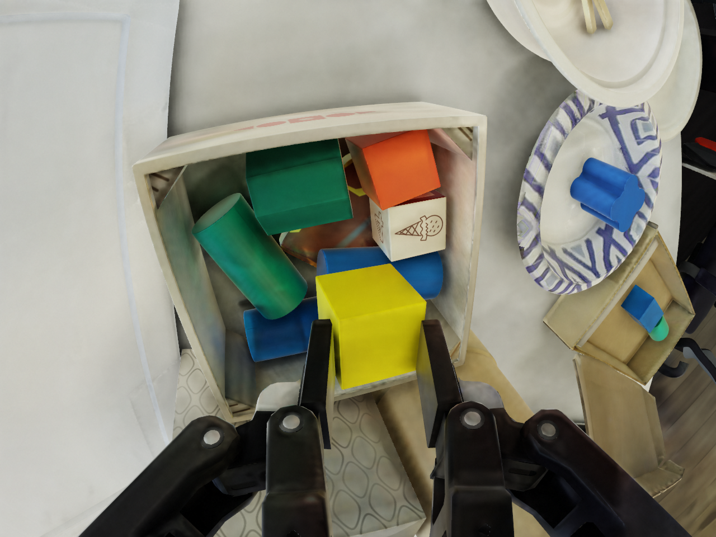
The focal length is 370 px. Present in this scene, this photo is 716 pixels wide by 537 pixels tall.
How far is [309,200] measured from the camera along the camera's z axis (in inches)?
5.56

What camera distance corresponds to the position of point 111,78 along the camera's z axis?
114mm

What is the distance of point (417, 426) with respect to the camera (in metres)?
0.177

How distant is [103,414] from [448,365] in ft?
0.639

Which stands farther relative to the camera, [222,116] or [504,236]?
[504,236]

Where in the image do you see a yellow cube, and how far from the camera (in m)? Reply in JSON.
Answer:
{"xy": [364, 315], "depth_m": 0.110}

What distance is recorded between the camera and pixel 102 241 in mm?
141

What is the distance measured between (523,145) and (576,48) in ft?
0.249

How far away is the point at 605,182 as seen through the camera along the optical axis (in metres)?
0.210

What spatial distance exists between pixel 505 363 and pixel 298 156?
26.7 cm

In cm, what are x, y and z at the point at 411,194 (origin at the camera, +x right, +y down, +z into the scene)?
(2.3, -3.2, 15.7)

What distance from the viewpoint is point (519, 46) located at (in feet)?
0.582

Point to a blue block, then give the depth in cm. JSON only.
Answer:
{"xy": [597, 189], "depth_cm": 21.2}

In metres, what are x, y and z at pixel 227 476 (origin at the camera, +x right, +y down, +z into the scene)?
(-0.031, 0.049, 0.074)

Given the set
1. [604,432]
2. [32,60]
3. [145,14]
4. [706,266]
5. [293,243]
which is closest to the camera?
[32,60]

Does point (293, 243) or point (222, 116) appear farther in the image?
point (293, 243)

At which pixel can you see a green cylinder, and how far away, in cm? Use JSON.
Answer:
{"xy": [267, 281], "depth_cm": 17.0}

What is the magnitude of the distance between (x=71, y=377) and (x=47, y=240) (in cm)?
7.5

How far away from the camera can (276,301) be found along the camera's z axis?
0.576ft

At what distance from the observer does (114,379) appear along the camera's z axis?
170mm
